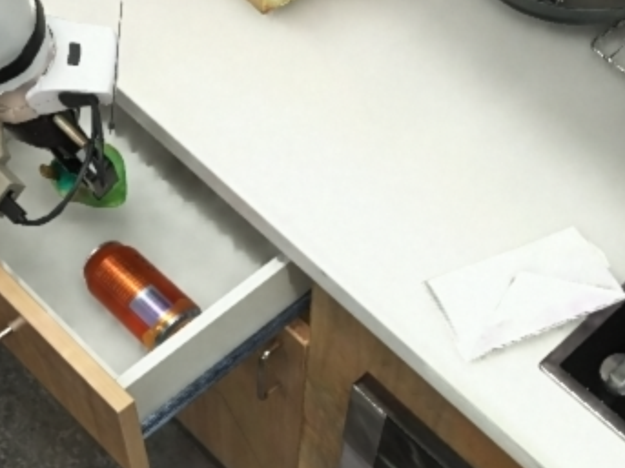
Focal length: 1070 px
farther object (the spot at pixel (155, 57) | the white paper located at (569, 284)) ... the spot at pixel (155, 57)
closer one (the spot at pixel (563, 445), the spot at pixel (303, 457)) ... the spot at pixel (563, 445)
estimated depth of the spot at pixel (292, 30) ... 44.5 inches
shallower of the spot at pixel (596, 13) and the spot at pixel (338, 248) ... the spot at pixel (338, 248)
